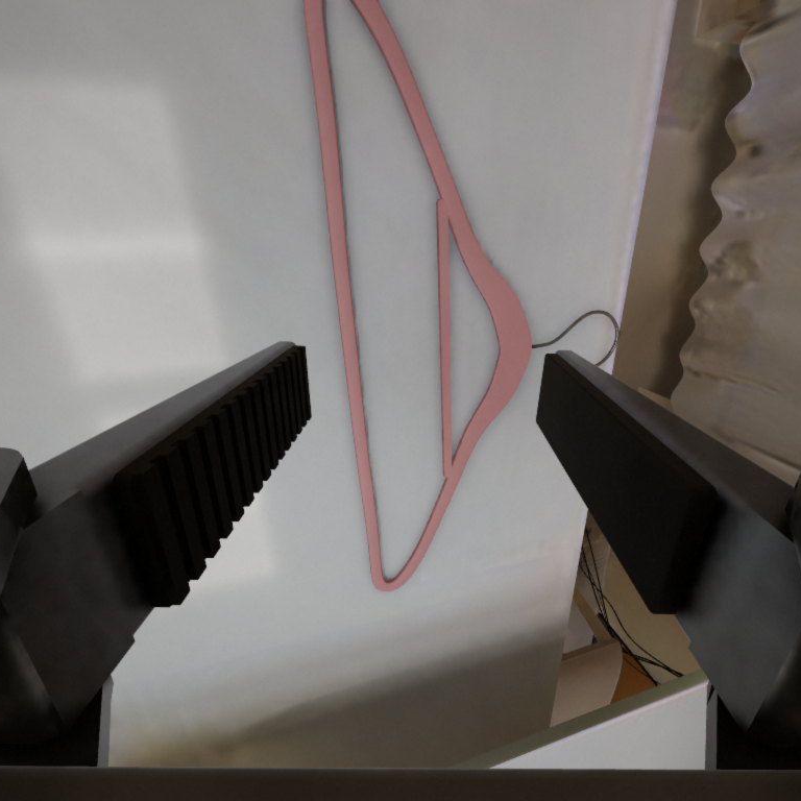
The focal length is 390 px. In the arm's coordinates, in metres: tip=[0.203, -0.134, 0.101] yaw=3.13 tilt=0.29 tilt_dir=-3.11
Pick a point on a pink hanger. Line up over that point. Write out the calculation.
Pink hanger: pixel (505, 372)
Going straight down, the gripper lands at: (359, 305)
Error right in the picture ≈ 0.107 m
Error up in the picture ≈ -0.049 m
Picture right, in the arm's axes = (cos(yaw), sin(yaw)) = (cos(3.13), sin(3.13)) = (-1.000, 0.012)
Picture up, in the arm's axes = (-sin(yaw), cos(yaw)) = (-0.012, -1.000)
Move = error right * picture right + error up * picture up = 0.107 * (-1.000, 0.012) + (-0.049) * (-0.012, -1.000) = (-0.106, 0.050) m
New position = tip + move = (0.203, -0.134) + (-0.106, 0.050) = (0.097, -0.084) m
Length of the move = sqrt((-0.106)^2 + 0.050^2) = 0.117 m
Lined up already (within 0.02 m)? 0.117 >= 0.02, so no
